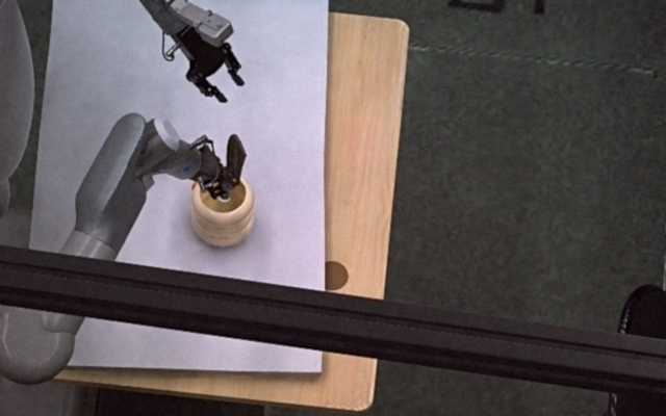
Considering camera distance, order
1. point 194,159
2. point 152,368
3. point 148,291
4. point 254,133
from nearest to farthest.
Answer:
point 148,291, point 194,159, point 152,368, point 254,133

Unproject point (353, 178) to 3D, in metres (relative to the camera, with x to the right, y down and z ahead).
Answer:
(0.035, -0.052, 3.588)

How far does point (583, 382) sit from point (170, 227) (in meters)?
1.78

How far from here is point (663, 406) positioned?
3370mm

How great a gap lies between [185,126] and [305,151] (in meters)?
0.21

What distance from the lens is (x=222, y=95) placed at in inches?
135.80

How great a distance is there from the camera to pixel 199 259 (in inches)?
136.40

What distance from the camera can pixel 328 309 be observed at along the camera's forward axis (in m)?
1.79

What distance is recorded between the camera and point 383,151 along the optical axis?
362.0 centimetres

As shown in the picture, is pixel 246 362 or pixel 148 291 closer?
pixel 148 291

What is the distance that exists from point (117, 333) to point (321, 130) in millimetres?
528

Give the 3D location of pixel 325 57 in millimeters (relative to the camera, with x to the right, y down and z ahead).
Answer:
(-14, -269, 3693)

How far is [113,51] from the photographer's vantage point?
367.7cm

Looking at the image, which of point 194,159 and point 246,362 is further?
point 246,362

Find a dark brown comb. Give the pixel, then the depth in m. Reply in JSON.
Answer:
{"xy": [234, 151], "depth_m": 3.210}

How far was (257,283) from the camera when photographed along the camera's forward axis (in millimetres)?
1799

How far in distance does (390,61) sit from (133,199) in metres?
0.84

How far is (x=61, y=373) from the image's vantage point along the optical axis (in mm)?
3367
